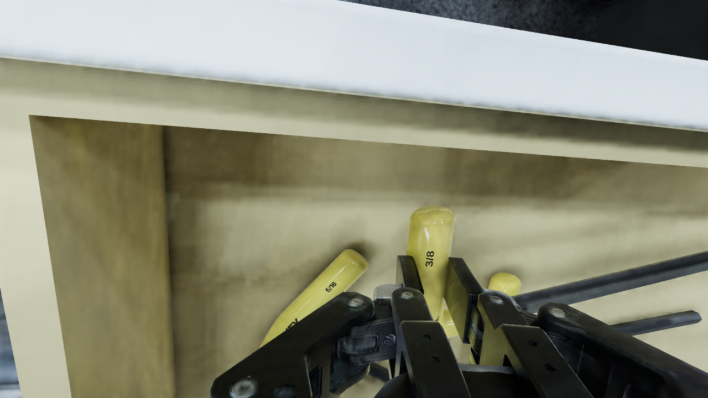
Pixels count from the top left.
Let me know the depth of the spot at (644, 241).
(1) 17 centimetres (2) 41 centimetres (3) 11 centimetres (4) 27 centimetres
4
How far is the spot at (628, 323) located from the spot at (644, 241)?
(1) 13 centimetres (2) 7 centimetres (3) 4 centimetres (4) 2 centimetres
2
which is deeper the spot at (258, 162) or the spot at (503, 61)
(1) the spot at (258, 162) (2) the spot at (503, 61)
1
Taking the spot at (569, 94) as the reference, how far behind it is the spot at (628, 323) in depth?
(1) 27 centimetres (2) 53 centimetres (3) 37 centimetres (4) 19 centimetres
4
